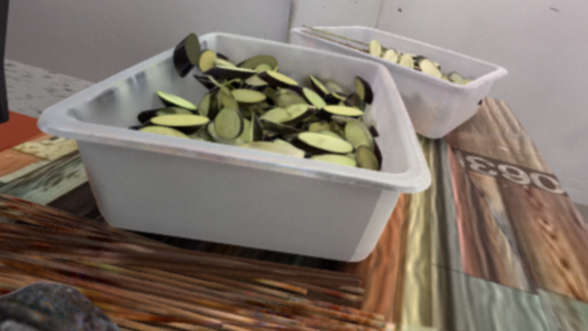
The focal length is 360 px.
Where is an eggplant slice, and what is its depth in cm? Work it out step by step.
Position in the image: (306, 142)
Endpoints: (287, 139), (352, 148)
Size in the image = √((352 - 287)² + (148 - 139)²) = 66 px
Real size ≈ 5.4 cm
Distance from the camera = focal length × real size / size in the image = 360 × 5.4 / 66 = 29.5 cm
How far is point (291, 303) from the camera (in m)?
0.220
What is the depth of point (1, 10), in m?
0.194
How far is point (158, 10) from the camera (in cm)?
184.3
